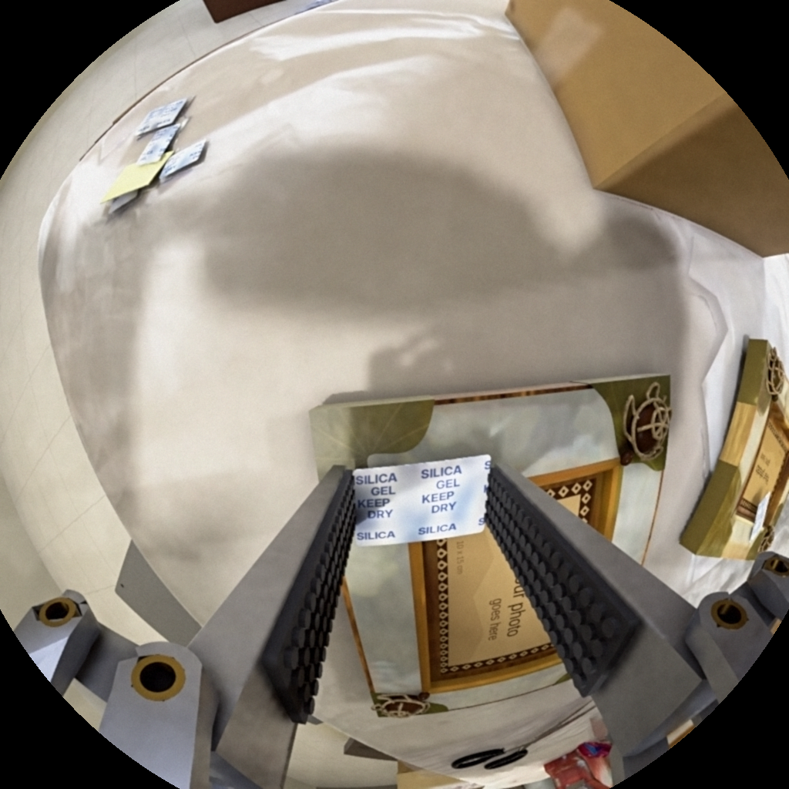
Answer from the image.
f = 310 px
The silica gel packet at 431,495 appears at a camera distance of 9.4 centimeters.
